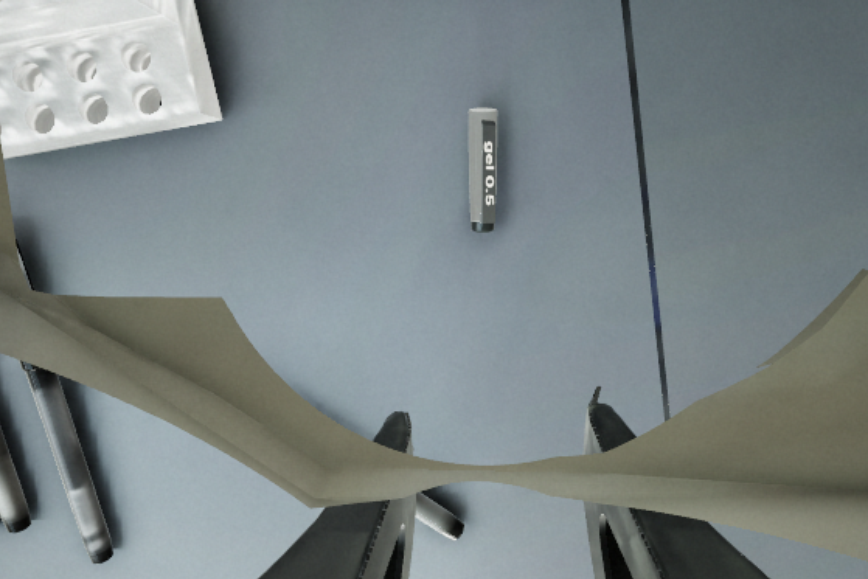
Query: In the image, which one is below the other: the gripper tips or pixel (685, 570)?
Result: Pixel (685, 570).
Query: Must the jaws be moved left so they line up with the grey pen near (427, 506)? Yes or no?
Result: Yes.
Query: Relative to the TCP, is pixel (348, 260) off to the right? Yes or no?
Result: No.
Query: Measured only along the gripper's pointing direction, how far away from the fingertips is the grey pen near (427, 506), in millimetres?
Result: Approx. 81 millimetres.
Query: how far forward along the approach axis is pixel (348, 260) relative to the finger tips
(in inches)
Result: Approx. 5.4 inches.
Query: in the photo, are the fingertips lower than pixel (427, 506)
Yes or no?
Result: No.
